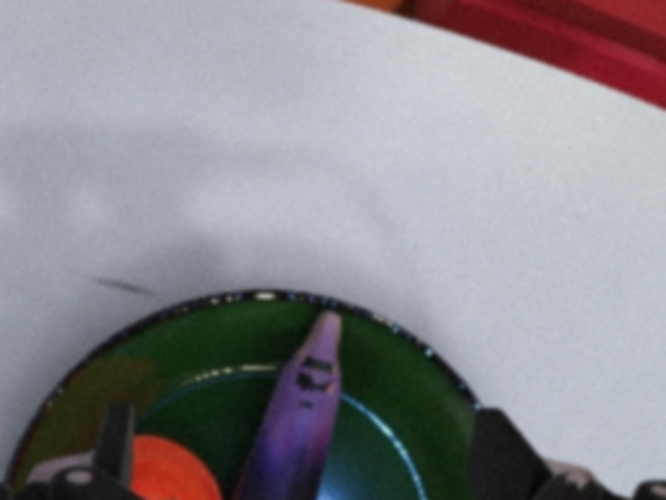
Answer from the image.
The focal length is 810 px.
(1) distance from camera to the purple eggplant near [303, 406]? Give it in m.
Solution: 0.310 meters
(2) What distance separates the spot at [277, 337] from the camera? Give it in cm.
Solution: 33.6 centimeters
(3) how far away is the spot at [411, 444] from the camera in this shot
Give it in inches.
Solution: 13.8 inches
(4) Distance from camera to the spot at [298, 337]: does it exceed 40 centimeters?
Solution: no
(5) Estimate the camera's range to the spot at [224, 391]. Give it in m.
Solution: 0.341 meters
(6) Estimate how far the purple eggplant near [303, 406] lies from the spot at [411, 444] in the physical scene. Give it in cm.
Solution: 6.7 centimeters
